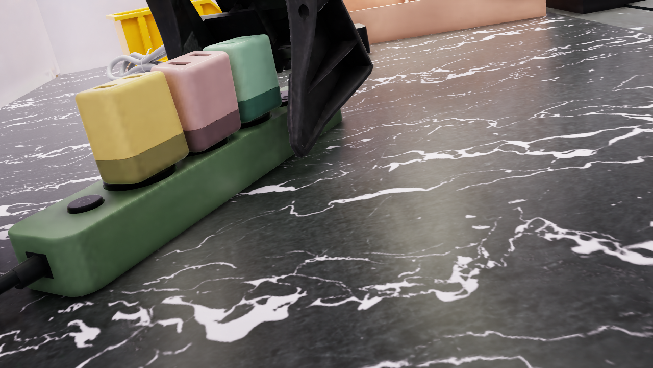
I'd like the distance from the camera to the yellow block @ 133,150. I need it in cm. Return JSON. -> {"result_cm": 27.1}
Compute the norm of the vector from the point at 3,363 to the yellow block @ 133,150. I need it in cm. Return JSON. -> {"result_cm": 10.2}
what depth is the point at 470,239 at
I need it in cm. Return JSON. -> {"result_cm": 24.2}
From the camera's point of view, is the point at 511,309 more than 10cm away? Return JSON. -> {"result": true}
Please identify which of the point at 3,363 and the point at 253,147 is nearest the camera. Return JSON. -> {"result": "point at 3,363"}
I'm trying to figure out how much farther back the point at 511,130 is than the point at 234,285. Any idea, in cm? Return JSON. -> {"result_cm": 11.7}
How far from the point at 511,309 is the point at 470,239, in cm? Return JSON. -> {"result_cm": 5.1}
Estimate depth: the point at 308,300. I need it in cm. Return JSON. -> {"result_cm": 22.0}
